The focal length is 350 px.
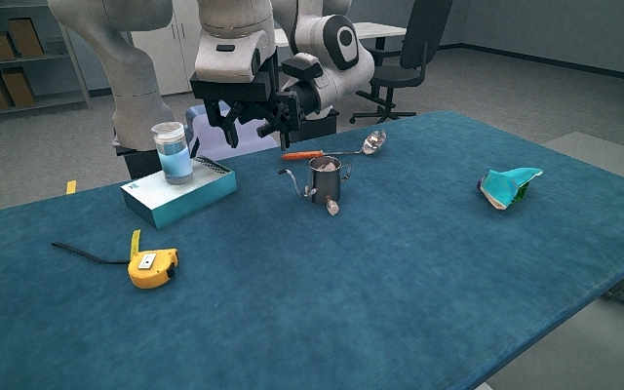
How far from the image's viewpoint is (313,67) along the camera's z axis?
707 mm

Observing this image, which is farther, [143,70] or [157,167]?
[157,167]

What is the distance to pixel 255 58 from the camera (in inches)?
15.82

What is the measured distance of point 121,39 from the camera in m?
0.835

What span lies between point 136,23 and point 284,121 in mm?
504

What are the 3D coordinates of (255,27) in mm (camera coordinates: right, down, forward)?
(-64, -192, 397)

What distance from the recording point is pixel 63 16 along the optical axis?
74.6cm

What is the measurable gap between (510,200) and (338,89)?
418 mm

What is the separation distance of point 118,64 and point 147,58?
0.237ft

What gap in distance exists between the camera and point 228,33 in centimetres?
39.3

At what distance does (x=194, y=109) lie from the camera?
110.1 cm

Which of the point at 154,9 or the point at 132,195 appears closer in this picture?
the point at 132,195

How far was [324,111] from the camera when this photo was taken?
1.118m

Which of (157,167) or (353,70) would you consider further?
(157,167)

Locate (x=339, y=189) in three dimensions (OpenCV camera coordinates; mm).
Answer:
(57, -11, 703)

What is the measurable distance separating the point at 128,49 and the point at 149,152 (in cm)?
25.2

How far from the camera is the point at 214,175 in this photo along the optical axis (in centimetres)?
70.9
